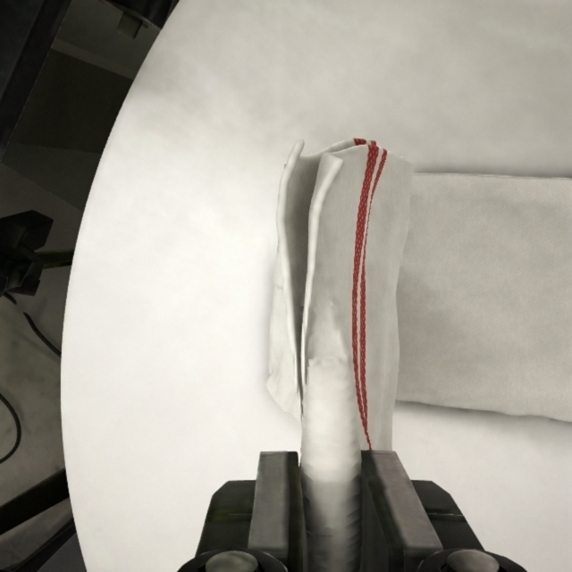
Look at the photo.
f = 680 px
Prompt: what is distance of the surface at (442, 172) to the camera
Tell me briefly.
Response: It's about 40.5cm away.

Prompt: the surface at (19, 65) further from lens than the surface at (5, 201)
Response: No.

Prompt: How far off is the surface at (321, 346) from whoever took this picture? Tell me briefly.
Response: It's roughly 11.5cm from the lens.

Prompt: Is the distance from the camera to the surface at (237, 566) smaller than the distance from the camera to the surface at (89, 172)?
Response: Yes.

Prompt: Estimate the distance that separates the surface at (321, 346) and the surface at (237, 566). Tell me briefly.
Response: Estimated: 5.0cm.

